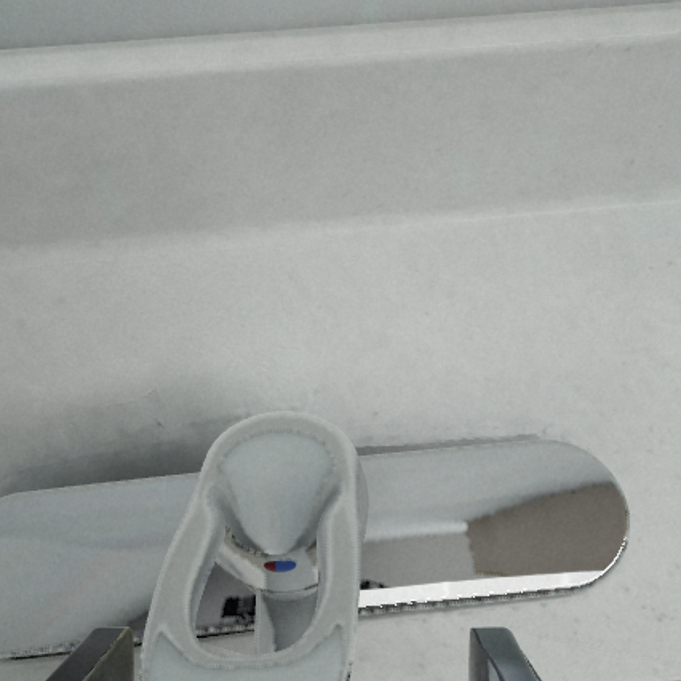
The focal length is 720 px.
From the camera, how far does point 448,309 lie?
0.313 metres

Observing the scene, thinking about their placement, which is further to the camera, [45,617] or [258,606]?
[45,617]

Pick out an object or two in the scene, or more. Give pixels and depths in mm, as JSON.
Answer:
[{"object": "faucet base plate", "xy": [435, 553], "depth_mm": 256}, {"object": "faucet lever handle", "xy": [270, 539], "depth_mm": 167}]

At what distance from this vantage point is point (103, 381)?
29.9 cm

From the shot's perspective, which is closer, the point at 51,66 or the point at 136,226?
the point at 51,66

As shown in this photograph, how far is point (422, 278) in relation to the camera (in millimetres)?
318

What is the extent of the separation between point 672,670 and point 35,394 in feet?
0.873

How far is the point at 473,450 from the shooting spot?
0.899ft

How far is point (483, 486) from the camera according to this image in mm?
267

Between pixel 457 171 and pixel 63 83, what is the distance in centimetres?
15.3

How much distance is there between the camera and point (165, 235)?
320mm

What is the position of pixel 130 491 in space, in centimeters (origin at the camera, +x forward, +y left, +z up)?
(26.5, 7.7, -5.5)

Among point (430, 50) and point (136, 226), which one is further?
point (136, 226)

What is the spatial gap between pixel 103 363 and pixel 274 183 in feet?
0.337

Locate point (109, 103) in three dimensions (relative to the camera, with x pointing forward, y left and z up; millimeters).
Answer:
(242, 76, 79)

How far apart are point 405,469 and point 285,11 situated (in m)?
0.162

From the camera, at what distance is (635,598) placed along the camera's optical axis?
0.267 metres

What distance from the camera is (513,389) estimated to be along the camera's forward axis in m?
0.299
